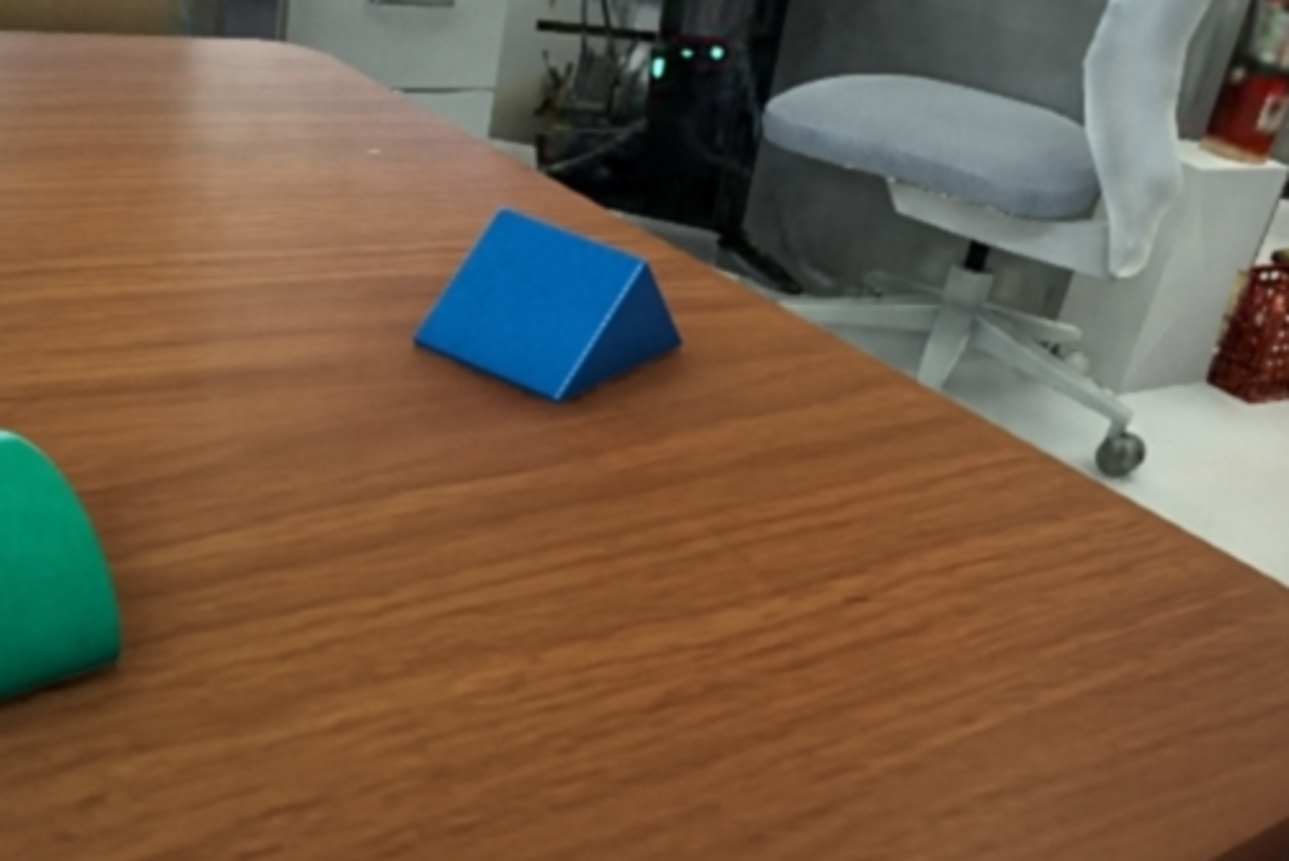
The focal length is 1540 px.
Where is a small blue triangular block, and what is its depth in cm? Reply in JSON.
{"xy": [610, 301], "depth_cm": 24.3}
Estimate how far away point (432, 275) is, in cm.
28.1
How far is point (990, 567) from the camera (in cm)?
21.8
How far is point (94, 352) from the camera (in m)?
0.23
